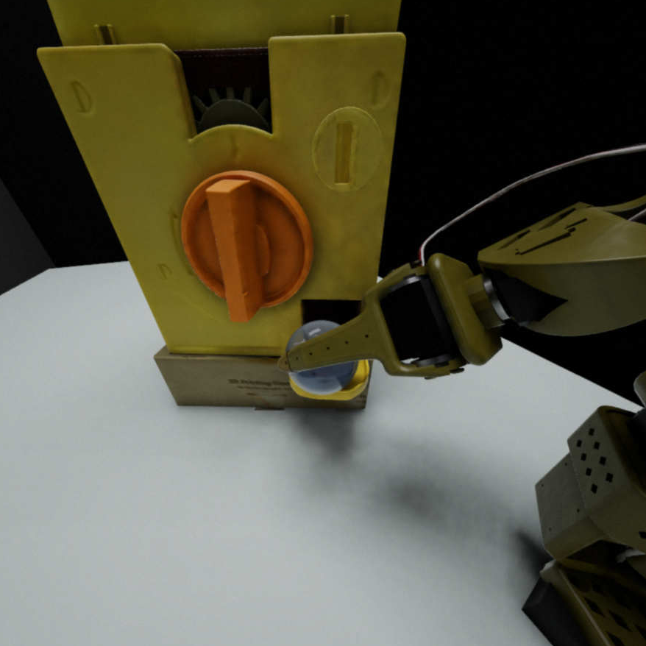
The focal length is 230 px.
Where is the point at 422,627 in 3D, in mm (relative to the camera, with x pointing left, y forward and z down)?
(-57, 122, 175)

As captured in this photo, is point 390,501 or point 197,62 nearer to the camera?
point 197,62

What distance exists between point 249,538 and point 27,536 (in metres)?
0.162

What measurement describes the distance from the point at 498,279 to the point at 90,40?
0.806 feet

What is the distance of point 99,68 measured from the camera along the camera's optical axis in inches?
4.81

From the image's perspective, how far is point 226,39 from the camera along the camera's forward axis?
13.0cm

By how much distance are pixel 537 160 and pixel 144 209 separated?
145.4 centimetres

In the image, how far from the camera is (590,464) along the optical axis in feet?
0.354

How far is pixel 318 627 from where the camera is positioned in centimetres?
12.0

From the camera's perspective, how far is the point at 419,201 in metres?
1.563

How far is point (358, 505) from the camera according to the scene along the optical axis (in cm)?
17.2

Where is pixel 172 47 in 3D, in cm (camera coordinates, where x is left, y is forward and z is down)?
(8.5, 13.1, -15.2)

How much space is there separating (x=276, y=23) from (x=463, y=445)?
0.334 m

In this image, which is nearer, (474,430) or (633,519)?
(633,519)

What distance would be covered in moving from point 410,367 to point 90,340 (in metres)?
0.497

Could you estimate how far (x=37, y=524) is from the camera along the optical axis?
15.4 centimetres

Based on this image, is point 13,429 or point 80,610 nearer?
point 80,610

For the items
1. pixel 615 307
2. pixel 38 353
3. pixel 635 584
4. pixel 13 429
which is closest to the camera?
pixel 615 307

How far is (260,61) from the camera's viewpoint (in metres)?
0.131

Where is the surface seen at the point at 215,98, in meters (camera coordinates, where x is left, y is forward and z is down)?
(0.064, 0.139, -0.132)

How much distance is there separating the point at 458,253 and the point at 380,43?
1508 millimetres

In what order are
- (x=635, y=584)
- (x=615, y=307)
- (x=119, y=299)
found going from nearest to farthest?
(x=615, y=307)
(x=635, y=584)
(x=119, y=299)

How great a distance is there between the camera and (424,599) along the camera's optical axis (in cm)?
13.1
